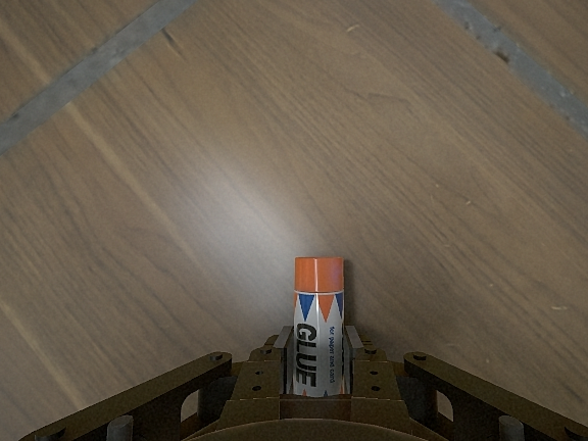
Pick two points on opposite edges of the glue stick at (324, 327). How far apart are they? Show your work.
Actual size: about 2.6 cm
Edge pixels: (294, 327), (343, 327)
Size in the image = 343 - 294 = 49 px
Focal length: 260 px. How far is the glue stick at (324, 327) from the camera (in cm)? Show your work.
Depth = focal length * actual size / size in the image = 260 * 2.6 / 49 = 13.8 cm
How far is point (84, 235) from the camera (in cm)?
16.9
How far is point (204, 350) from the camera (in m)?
0.16
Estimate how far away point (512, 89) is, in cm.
17.8
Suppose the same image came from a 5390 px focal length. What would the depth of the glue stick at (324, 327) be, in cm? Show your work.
Depth = focal length * actual size / size in the image = 5390 * 2.6 / 49 = 286.0 cm
